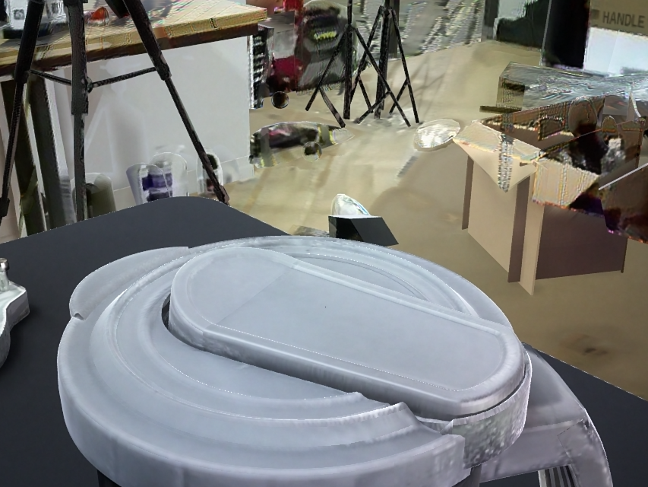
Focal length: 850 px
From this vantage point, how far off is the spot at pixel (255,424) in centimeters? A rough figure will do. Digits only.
13

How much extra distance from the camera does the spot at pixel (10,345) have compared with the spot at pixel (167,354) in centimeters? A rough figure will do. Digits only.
45

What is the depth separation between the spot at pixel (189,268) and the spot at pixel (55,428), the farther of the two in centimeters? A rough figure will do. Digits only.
35

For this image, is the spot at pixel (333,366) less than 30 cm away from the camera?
Yes

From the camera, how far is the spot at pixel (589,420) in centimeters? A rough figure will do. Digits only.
18

